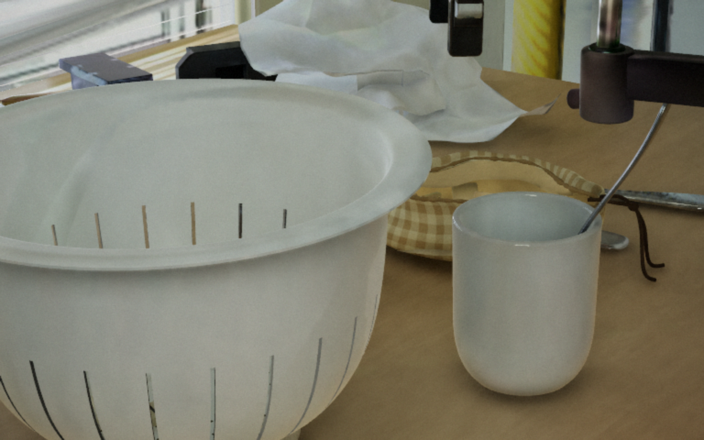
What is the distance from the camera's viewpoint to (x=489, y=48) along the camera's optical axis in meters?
2.207

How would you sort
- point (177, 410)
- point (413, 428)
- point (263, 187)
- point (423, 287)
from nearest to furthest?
point (177, 410) → point (413, 428) → point (263, 187) → point (423, 287)

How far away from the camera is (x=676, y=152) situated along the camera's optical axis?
1.267 meters

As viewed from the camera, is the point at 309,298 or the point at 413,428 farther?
the point at 413,428

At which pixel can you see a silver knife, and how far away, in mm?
(644, 197), 1146 mm

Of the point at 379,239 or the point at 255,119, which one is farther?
the point at 255,119

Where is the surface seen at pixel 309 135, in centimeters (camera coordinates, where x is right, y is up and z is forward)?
(-2.4, 4.8, 86.4)

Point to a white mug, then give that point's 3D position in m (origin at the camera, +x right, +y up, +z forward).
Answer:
(537,324), at (0.100, -0.057, 0.829)

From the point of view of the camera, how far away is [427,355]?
91.3 centimetres

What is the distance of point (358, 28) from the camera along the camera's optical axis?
4.362 feet

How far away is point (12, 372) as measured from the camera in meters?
0.720

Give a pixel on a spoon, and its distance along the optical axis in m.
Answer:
(640, 153), 0.807 m

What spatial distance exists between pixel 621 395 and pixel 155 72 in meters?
0.791

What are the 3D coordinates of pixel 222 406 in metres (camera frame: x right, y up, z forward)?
(-0.060, -0.086, 0.710)

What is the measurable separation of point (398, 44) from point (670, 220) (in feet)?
1.061

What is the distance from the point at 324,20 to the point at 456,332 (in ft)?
1.689

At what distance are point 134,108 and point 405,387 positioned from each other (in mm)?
223

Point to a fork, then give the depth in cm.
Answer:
(621, 241), 106.8 cm

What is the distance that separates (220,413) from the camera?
2.337 feet

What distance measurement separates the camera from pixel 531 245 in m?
0.812

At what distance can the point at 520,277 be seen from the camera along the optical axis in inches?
32.25
